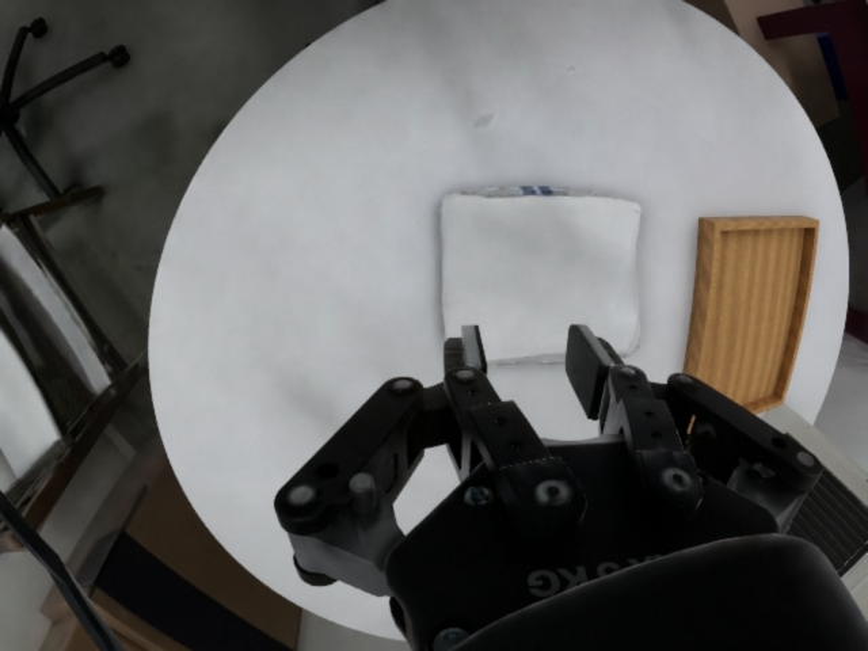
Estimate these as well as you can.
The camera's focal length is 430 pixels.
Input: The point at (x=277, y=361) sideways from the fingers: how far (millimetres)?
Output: left 171 millimetres
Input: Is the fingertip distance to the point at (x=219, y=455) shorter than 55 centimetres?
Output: yes
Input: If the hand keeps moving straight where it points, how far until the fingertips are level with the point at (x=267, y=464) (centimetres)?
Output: 15.2 centimetres
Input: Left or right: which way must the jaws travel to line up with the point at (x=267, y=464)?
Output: left
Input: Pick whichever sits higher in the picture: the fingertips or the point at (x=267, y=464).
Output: the fingertips
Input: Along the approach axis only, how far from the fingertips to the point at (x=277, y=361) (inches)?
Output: 6.2 inches
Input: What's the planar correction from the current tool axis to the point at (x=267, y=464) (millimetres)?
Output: left 202 millimetres, down 206 millimetres
